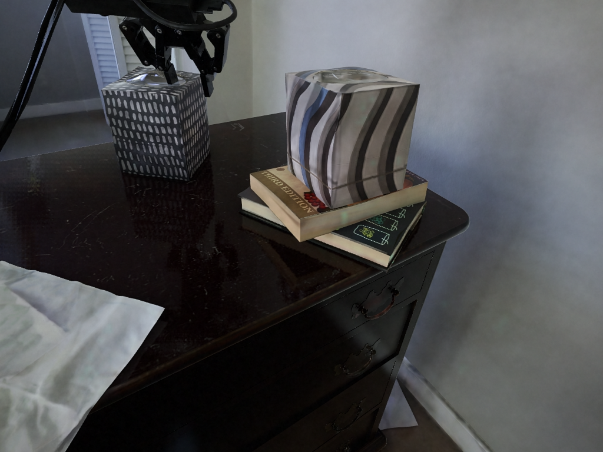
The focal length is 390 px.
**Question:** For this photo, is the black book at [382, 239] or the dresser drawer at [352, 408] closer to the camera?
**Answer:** the black book

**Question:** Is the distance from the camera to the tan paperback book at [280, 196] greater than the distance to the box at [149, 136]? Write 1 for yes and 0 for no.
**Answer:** 0

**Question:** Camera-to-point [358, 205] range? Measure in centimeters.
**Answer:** about 46.8 cm

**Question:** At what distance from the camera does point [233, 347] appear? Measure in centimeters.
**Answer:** about 40.1 cm

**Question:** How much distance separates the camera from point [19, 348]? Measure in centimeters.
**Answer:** about 33.8 cm

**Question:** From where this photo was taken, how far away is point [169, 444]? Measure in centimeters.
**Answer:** about 44.0 cm

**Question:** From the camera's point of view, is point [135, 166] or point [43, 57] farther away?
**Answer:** point [135, 166]

